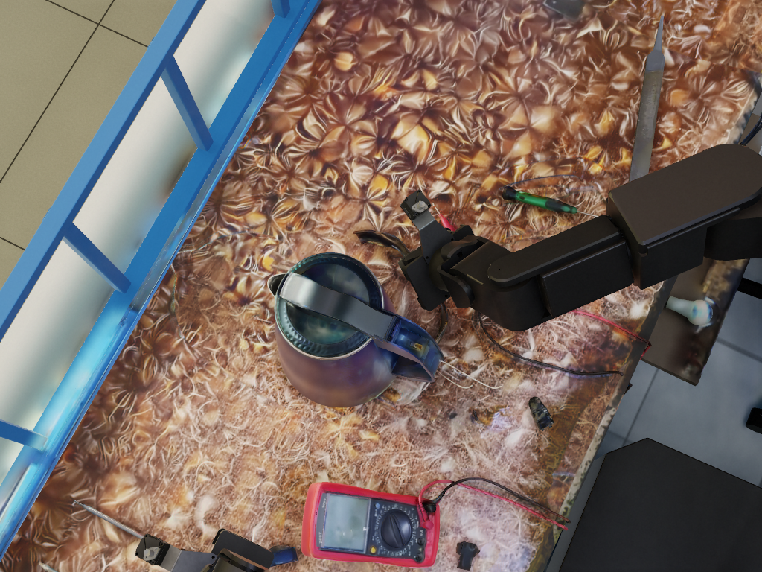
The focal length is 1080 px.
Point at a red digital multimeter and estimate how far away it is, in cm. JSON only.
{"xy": [355, 510], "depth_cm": 126.9}
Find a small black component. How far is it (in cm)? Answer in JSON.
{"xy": [540, 409], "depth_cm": 136.4}
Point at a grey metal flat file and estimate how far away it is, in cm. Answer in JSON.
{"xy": [656, 56], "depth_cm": 149.2}
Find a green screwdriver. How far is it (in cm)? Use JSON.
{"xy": [522, 196], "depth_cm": 143.5}
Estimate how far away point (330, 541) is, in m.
1.25
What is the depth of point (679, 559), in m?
2.06
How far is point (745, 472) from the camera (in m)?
2.35
